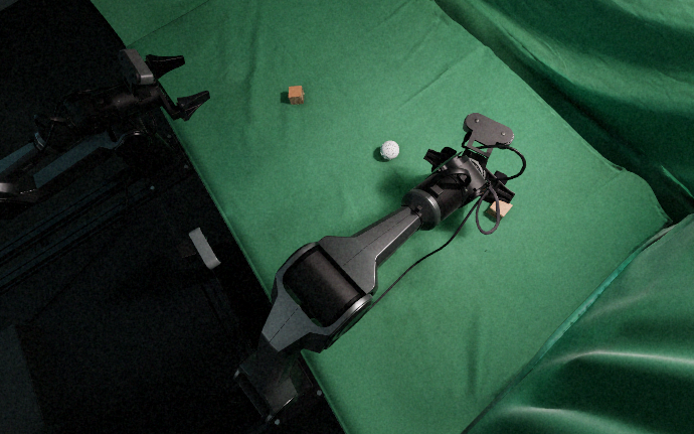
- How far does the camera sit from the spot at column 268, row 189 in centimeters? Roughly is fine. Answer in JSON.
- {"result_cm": 87}
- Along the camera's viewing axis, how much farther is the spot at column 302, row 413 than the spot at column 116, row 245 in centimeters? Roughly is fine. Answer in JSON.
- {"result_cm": 48}
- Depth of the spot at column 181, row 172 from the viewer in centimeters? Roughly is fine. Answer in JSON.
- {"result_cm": 93}
